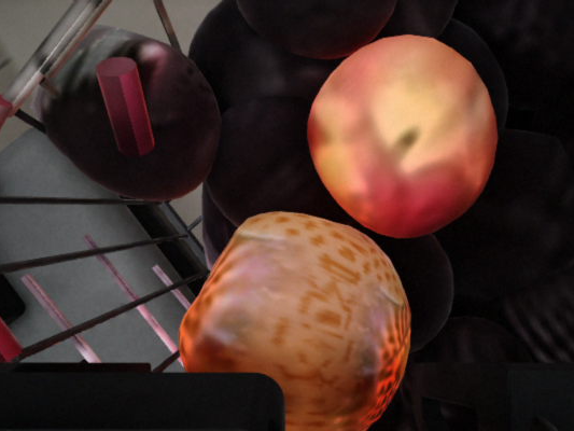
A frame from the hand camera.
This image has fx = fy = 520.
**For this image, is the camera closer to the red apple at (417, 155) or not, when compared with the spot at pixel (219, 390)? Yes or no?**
No

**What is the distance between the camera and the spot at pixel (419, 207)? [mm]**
188

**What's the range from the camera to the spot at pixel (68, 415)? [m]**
0.091

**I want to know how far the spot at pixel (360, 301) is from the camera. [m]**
0.170

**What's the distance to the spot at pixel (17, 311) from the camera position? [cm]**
64.8

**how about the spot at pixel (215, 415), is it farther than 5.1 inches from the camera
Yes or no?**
No

